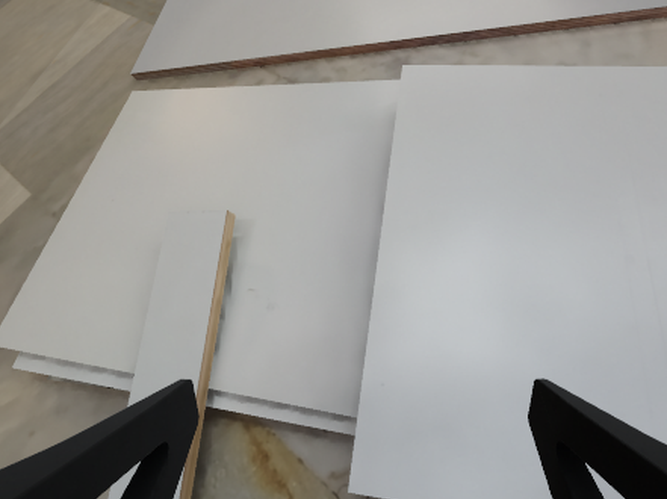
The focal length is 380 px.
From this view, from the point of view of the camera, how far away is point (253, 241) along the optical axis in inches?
22.11

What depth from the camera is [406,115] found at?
0.476m

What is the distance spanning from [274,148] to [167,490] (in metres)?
0.577

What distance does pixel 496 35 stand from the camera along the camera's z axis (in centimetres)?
66.0

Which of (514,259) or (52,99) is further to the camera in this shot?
(52,99)

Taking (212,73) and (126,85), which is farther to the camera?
(126,85)

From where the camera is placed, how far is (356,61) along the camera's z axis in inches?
29.39

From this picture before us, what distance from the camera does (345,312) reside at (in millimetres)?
476

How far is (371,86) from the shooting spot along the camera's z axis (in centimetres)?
61.8

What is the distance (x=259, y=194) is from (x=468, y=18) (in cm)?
51.7

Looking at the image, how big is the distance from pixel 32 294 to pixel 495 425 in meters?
0.692

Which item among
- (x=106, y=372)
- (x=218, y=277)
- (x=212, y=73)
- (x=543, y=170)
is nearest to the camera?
(x=543, y=170)

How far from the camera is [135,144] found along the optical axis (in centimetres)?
72.8

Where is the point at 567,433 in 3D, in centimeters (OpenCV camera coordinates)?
(5.1, 4.0, 7.9)

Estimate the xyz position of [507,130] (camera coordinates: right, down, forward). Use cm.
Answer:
(21.7, -14.8, 43.9)

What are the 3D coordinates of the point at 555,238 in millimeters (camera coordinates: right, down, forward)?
(238, -13, 378)

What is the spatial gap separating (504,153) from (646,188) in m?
0.154

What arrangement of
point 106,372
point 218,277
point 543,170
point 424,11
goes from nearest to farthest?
point 543,170, point 218,277, point 106,372, point 424,11

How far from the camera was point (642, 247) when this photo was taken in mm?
357

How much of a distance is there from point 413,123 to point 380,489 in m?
0.398

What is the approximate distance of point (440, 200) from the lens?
42.1 cm

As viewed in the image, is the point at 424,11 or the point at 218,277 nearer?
the point at 218,277

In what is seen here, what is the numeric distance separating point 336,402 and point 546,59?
65.1 centimetres
